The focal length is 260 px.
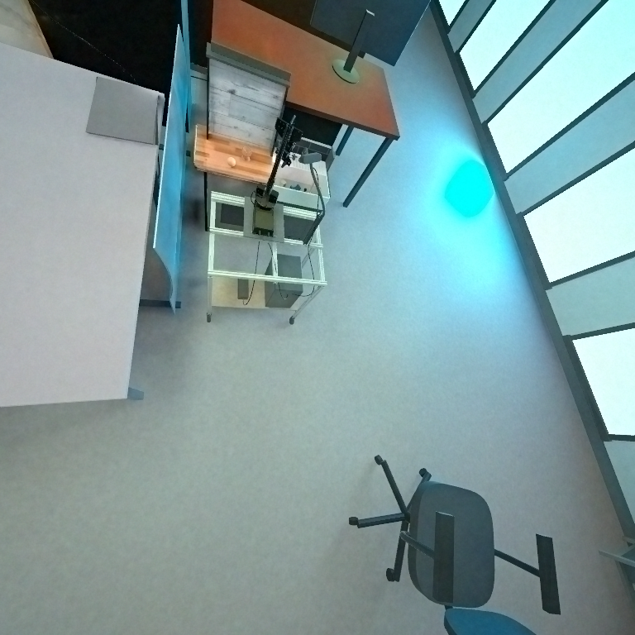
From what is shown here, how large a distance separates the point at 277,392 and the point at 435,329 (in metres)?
1.486

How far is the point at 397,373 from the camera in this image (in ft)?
6.576

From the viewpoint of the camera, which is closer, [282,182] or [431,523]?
[431,523]

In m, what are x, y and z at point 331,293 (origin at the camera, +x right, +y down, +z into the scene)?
(0.111, -0.187, 2.013)

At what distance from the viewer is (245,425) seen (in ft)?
4.934

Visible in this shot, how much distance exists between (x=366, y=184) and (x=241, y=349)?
200.3 cm

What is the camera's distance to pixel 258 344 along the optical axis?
66.05 inches

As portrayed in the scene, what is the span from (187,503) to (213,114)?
192.4cm

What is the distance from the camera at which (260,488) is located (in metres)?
1.434

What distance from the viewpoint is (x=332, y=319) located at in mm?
1942

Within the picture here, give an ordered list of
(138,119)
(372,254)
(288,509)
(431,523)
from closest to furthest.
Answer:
(138,119)
(431,523)
(288,509)
(372,254)

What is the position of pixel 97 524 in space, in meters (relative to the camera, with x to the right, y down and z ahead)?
(-0.970, 0.912, 1.159)

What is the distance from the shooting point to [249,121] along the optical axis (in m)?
1.349

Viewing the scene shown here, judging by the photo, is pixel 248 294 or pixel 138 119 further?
pixel 248 294

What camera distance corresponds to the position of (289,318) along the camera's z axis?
179.3 centimetres

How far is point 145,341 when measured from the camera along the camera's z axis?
1.448 metres

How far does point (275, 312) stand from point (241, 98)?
3.744 feet

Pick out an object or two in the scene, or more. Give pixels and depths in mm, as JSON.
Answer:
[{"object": "laptop", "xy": [116, 102], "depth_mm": 1047}]
